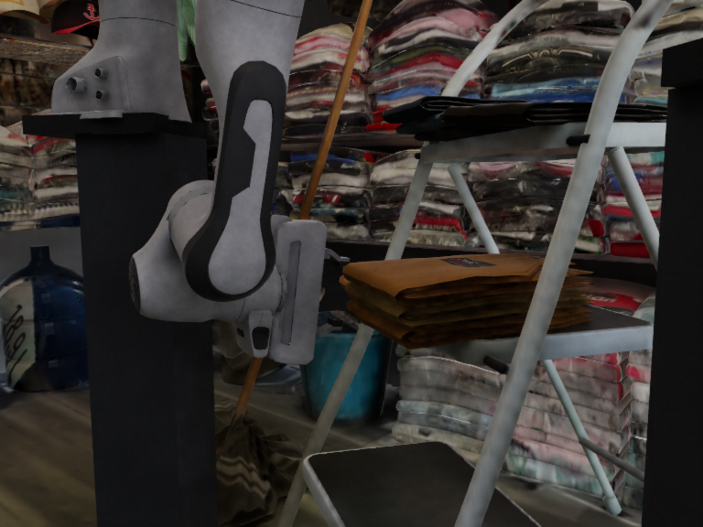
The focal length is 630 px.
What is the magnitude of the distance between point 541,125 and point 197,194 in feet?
1.318

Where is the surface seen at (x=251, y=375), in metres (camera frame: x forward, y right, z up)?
(1.439, -0.229, -0.256)

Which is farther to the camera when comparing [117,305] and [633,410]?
[633,410]

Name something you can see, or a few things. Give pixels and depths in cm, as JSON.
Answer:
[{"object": "mustard pants", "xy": [477, 274], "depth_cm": 69.5}]

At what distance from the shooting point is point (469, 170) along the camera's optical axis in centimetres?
144.9

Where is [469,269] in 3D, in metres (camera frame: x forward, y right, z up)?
(0.738, 0.138, -0.007)

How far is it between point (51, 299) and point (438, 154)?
5.087ft

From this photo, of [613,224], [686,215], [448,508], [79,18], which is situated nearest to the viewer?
[686,215]

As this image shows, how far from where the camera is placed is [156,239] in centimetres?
74.5

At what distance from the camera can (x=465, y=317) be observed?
27.41 inches

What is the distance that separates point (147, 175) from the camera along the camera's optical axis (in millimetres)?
895

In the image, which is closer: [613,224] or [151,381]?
[151,381]

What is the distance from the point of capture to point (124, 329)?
93.3 centimetres

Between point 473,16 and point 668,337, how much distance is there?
3.595ft

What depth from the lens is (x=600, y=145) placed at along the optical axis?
65.9 cm

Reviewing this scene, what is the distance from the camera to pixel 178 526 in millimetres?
958

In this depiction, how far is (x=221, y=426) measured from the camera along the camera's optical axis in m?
1.499

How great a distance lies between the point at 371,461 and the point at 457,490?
155 millimetres
